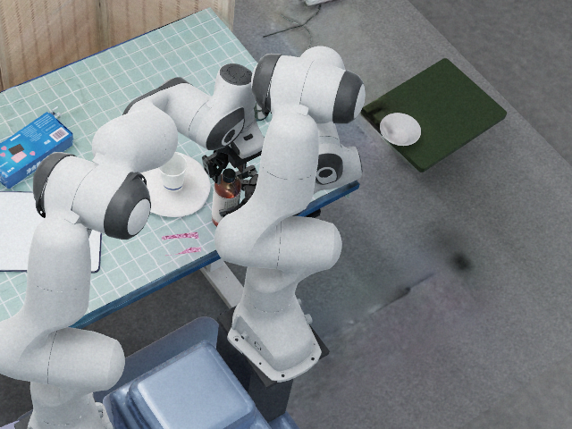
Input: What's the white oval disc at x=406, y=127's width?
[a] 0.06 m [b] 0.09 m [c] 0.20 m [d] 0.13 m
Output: [d] 0.13 m
